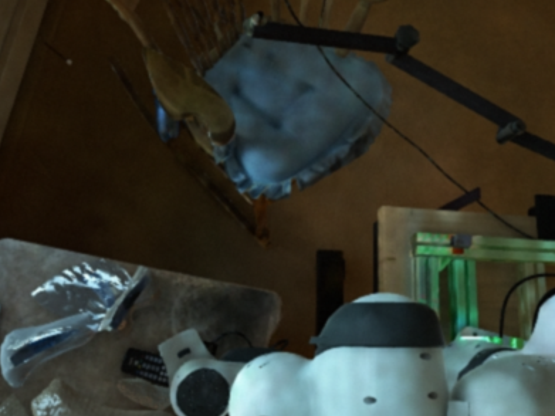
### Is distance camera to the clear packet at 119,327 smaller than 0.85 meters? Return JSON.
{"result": false}

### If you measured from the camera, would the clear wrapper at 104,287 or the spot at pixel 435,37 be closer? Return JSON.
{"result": "clear wrapper at 104,287"}

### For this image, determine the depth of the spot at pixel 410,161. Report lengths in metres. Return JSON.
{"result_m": 1.96}

